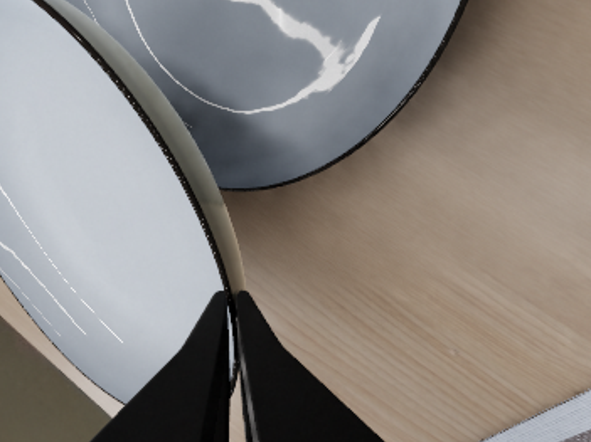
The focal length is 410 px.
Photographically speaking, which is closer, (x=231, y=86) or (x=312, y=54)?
(x=312, y=54)

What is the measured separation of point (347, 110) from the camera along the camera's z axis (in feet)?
0.522

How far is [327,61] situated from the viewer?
16.1 cm

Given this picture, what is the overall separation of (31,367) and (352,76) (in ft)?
5.926

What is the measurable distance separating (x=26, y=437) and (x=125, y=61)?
1733mm

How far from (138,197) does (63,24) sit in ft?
0.222

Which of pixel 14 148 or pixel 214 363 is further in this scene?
pixel 14 148

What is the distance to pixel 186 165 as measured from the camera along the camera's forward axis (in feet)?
0.310

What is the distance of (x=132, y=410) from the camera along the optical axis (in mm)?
57

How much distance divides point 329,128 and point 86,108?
0.089m

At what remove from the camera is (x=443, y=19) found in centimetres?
12.3

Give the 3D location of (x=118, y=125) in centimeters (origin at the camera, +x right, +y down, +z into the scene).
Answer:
(-6.0, -3.2, 13.4)

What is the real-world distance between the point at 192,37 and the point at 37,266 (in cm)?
14.5

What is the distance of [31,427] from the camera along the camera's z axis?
4.434ft

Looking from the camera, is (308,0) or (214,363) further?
(308,0)

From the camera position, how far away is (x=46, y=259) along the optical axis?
209 millimetres

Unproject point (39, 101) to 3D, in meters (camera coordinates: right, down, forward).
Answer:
(-0.101, -0.047, 0.153)

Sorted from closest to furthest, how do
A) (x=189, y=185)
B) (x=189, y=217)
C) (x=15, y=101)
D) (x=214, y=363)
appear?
1. (x=214, y=363)
2. (x=189, y=185)
3. (x=189, y=217)
4. (x=15, y=101)

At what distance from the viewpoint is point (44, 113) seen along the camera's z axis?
6.08 inches

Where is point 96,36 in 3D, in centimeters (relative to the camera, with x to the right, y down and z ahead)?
(-4.7, -4.4, 9.4)

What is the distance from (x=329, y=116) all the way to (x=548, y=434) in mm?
175

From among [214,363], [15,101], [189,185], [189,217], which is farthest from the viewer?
[15,101]

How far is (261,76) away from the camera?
0.574 ft
